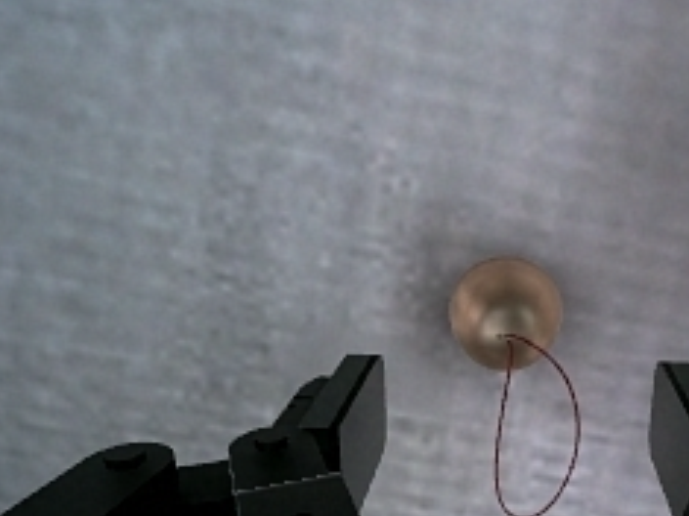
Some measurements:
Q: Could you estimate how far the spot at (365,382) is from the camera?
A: The spot at (365,382) sits about 13.6 centimeters away.
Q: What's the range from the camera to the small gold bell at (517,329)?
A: About 17.8 centimeters from the camera.
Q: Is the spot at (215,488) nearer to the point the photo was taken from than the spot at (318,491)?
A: no
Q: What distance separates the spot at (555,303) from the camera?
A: About 18.5 centimeters.
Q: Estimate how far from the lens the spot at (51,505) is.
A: Estimated at 10.1 centimeters.
